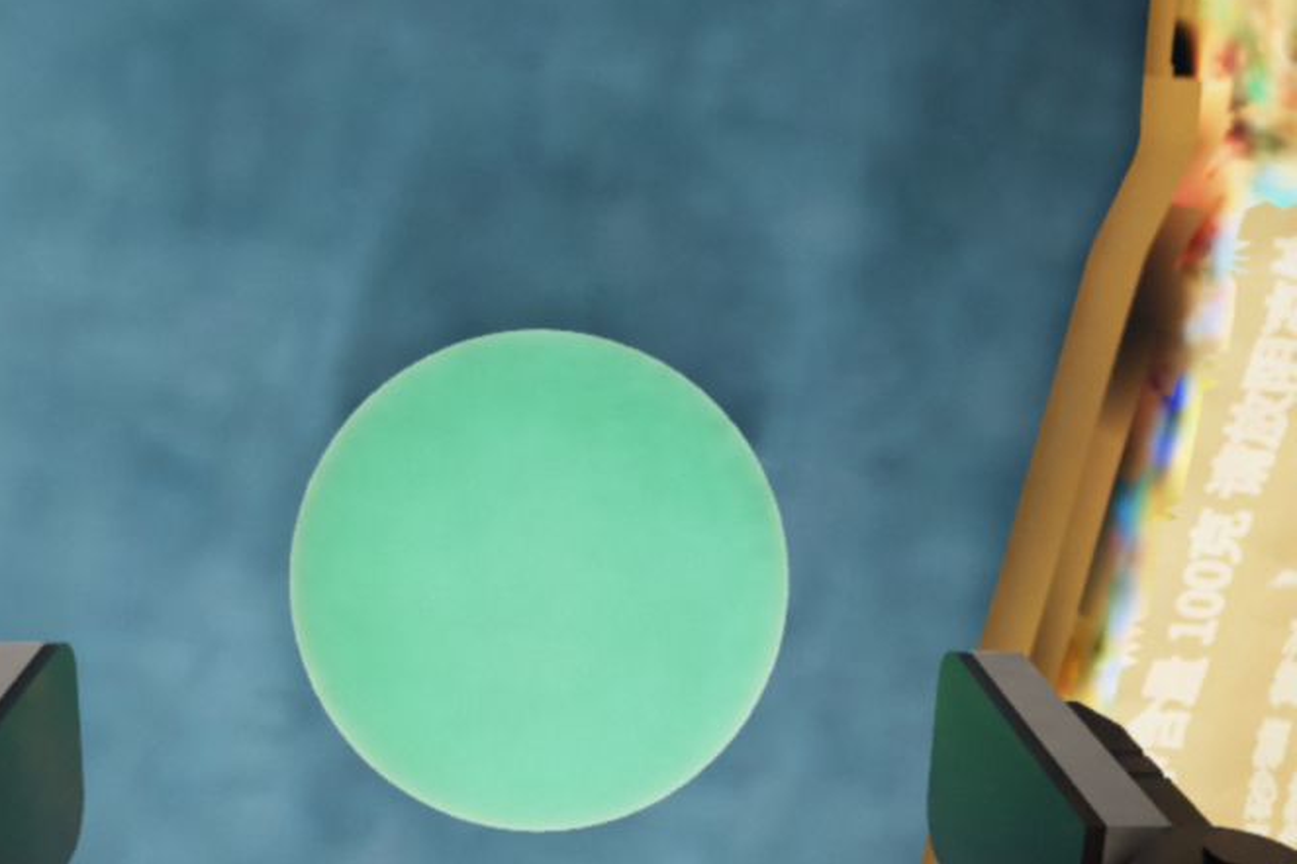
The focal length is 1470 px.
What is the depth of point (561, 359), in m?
0.173
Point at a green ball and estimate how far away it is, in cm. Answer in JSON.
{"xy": [502, 535], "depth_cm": 15.9}
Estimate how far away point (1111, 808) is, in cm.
11.2
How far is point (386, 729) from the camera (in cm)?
16.8
